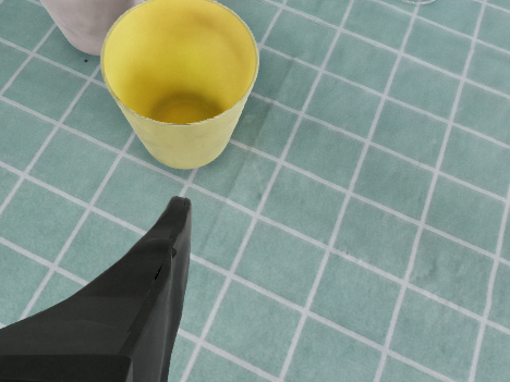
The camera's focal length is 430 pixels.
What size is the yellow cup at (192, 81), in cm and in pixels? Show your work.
True size ~ 8.4 cm
Edge pixels: (142, 2), (229, 139)
Apparent size = sqrt((229 - 142)**2 + (139 - 2)**2) = 162 px
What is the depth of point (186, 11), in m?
0.230
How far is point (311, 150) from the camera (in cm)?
28.3
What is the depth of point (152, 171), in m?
0.272
